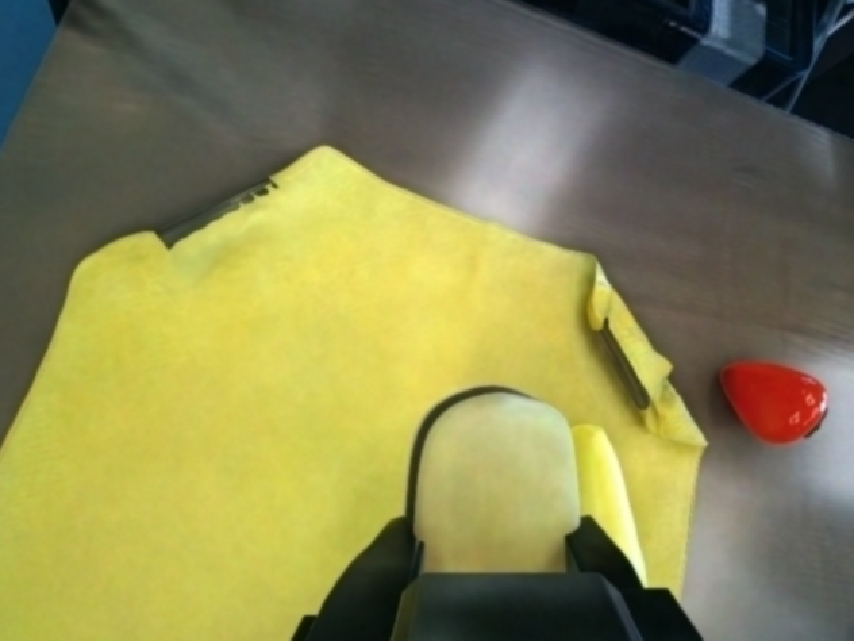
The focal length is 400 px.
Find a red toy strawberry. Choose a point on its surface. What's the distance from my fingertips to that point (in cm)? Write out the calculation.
Where the fingertips would meet: at (491, 544), depth ≈ 11.6 cm
Red toy strawberry: at (751, 390), depth ≈ 20.4 cm
Ahead = object depth − fingertip depth = 20.4 − 11.6 = 8.8 cm
Right of the fingertips ≈ 13.8 cm
Down from the fingertips ≈ -2.9 cm
Distance = √(ahead² + right² + down²) = √(8.8² + 13.8² + (-2.9)²) = 16.6 cm
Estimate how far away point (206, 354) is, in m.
0.165
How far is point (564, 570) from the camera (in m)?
0.100
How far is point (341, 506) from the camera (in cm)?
17.0
